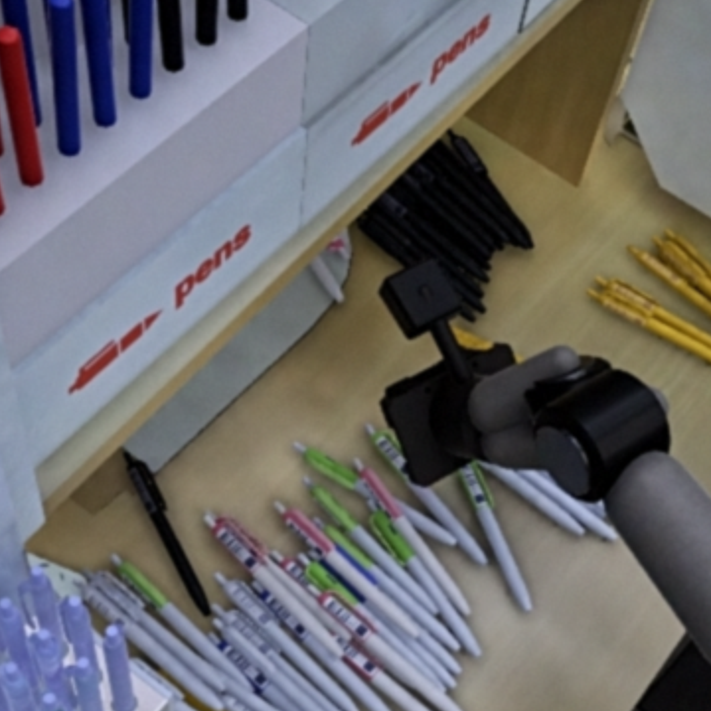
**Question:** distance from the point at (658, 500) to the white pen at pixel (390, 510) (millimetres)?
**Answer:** 300mm

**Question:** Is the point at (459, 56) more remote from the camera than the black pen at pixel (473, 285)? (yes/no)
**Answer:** no

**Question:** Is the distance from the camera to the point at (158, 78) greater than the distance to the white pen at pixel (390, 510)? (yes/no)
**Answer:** no

